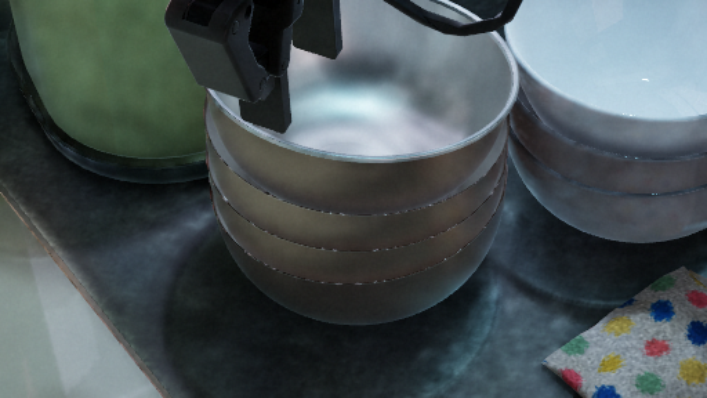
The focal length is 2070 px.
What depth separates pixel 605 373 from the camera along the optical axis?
0.986 m

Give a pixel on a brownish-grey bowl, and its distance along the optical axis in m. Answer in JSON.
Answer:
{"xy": [337, 268], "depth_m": 0.959}

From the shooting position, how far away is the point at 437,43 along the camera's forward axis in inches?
40.46

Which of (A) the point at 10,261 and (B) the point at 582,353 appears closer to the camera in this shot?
(B) the point at 582,353

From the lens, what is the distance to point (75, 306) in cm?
105.4

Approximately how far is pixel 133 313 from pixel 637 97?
0.917 feet

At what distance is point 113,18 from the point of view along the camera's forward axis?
40.51 inches

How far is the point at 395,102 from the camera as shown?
103.6 centimetres

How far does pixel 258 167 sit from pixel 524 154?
14.8 cm

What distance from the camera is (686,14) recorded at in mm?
1061

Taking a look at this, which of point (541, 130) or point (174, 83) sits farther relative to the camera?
point (174, 83)

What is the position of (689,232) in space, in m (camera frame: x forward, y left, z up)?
(1.020, -0.166, -0.017)

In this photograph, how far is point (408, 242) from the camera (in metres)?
0.954

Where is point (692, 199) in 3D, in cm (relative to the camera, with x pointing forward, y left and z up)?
(99.1, -16.3, 0.0)

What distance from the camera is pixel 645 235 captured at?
1.013 m

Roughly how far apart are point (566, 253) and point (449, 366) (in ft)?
0.309
